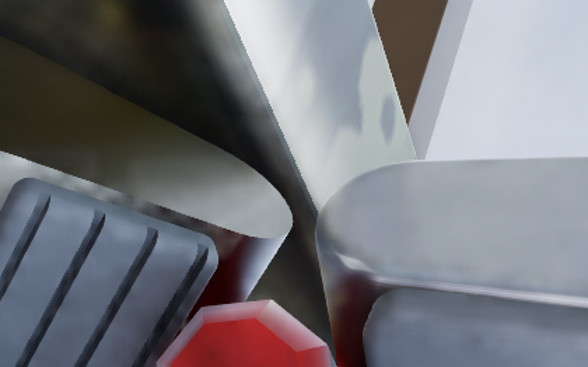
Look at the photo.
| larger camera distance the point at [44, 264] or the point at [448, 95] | The point at [448, 95]. |
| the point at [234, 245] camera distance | 0.073 metres. |
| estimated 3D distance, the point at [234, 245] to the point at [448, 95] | 0.588 metres. |
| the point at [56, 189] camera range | 0.066 metres. |
